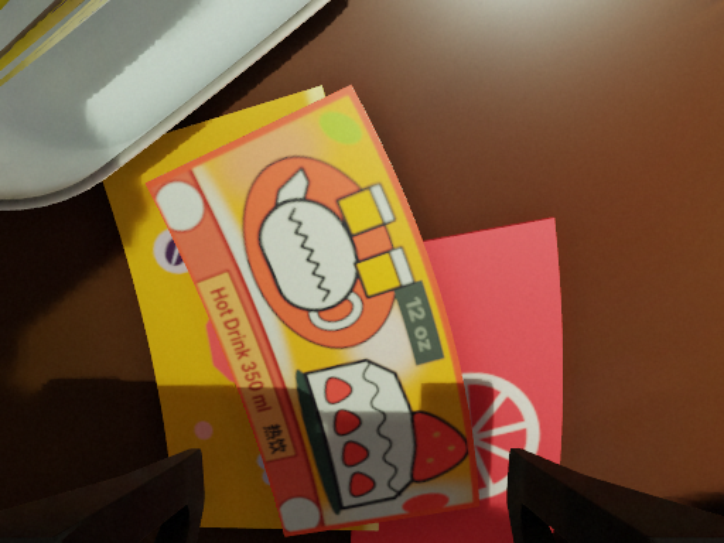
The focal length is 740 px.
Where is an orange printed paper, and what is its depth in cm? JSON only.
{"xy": [338, 231], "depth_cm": 18.3}
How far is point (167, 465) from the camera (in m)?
0.147
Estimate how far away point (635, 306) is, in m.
0.197
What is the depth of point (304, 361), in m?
0.192
